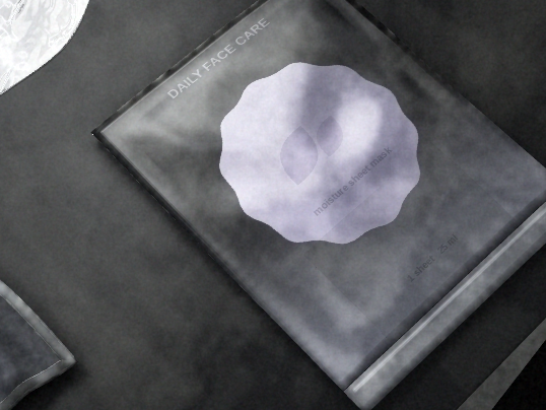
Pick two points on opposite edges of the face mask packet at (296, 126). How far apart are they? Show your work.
Actual size ≈ 15.7 cm
Edges: (209, 37), (452, 287)
Size in pixels = √((452 - 209)² + (287 - 37)²) = 349 px
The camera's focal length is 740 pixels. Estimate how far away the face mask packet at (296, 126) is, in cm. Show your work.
Depth = focal length · actual size / size in pixels = 740 · 15.7 / 349 = 33.3 cm
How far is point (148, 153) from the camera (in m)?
0.324
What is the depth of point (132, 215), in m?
0.322
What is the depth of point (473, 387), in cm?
29.9
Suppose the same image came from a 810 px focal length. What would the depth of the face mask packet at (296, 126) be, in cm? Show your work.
Depth = focal length · actual size / size in pixels = 810 · 15.7 / 349 = 36.4 cm
